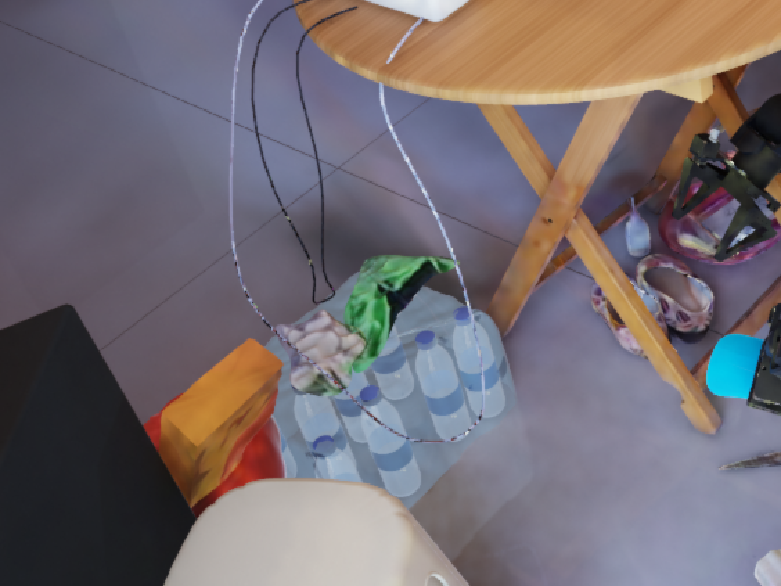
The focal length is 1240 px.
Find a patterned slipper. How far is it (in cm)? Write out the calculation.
Location: (693, 301)
Opposite edges: (660, 307), (701, 279)
Size in the image = sqrt((701 - 660)**2 + (307 - 279)**2) = 50 px
Actual size ~ 8.0 cm
Depth = focal length * actual size / size in the image = 1240 * 8.0 / 50 = 198.4 cm
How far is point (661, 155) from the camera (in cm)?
227.2
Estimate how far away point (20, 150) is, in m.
2.671
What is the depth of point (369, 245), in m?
2.228
